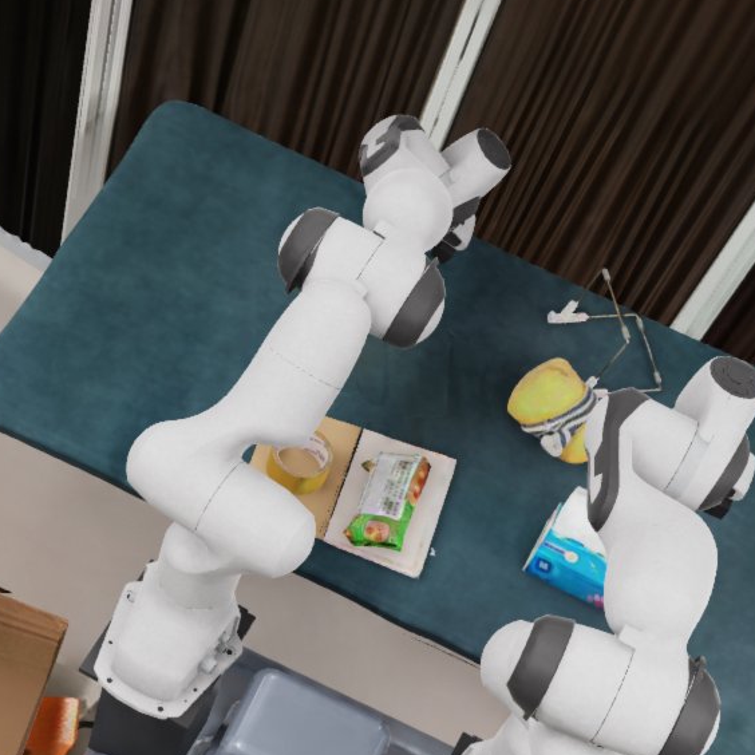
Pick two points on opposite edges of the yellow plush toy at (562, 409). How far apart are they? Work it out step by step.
Real size ≈ 11.0 cm
Endpoints: (536, 437), (588, 384)
Size in pixels = √((588 - 536)² + (437 - 384)²) = 74 px
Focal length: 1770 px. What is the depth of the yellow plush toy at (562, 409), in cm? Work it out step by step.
Depth = focal length × real size / size in pixels = 1770 × 11.0 / 74 = 263.1 cm
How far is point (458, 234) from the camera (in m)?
2.649
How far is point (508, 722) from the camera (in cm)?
225.0
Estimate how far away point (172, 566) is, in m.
2.277
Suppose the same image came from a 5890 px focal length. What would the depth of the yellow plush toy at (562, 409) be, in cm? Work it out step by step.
Depth = focal length × real size / size in pixels = 5890 × 11.0 / 74 = 875.5 cm
